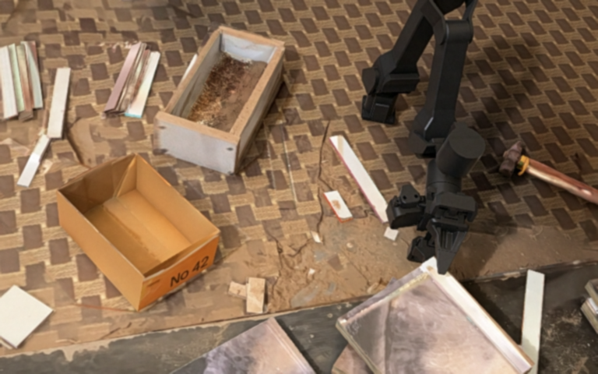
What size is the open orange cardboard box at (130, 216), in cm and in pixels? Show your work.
Actual size ≈ 23.3 cm
Edge pixels: (88, 169), (187, 280)
Size in the image = √((187 - 88)² + (280 - 169)²) = 149 px
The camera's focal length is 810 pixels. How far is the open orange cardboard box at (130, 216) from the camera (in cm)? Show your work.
Distance from the camera = focal length · actual size / size in the image = 810 · 23.3 / 149 = 126.7 cm
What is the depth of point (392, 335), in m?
1.13
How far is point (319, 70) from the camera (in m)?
1.63
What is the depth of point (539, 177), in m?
1.50
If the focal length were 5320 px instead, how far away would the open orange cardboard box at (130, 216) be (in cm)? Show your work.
Distance from the camera = focal length · actual size / size in the image = 5320 · 23.3 / 149 = 831.9 cm
